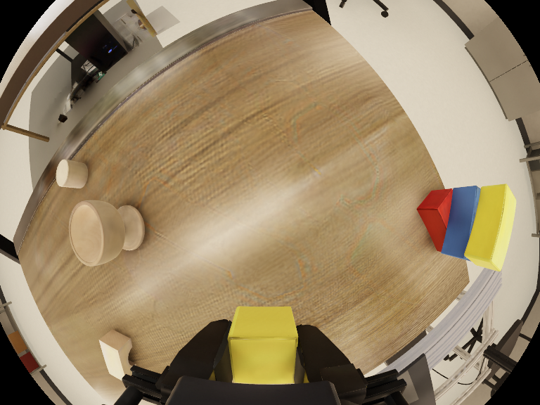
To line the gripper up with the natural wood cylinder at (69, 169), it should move 19.8 cm to the left and 10.4 cm up.
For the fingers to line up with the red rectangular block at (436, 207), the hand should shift 14.7 cm to the right.
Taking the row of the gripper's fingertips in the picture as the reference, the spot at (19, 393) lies below it.
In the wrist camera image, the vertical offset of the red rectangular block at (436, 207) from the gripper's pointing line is 6.6 cm up.
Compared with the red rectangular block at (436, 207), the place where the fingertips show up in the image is lower.
